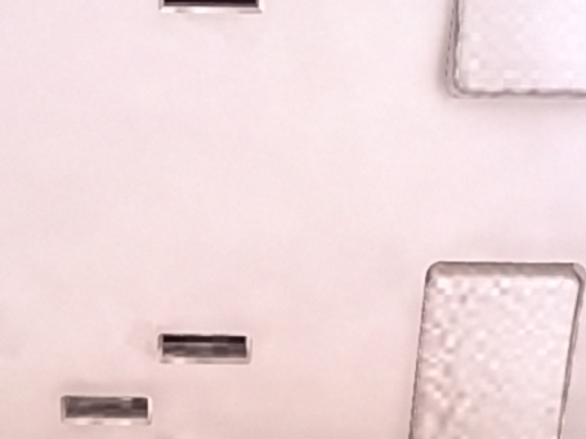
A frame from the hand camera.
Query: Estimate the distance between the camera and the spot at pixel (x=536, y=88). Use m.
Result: 0.082 meters
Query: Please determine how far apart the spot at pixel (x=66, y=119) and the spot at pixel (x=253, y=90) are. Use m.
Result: 0.016 meters
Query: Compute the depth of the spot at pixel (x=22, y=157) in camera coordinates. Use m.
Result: 0.082 meters
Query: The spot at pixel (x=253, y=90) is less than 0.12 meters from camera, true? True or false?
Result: true
